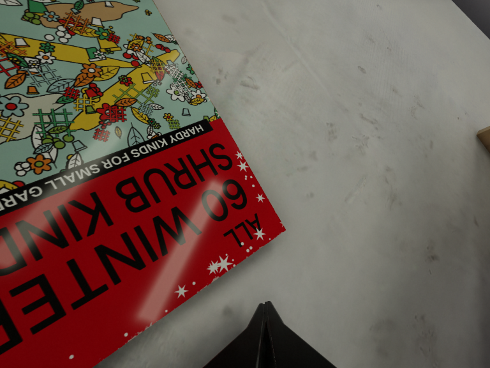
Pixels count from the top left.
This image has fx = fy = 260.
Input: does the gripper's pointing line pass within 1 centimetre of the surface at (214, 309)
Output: No.
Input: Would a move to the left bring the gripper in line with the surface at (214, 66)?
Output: Yes.
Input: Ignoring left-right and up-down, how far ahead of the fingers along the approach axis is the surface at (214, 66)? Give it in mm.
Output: 46 millimetres along the approach axis.
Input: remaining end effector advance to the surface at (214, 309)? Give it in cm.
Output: I'd say 1.2 centimetres.
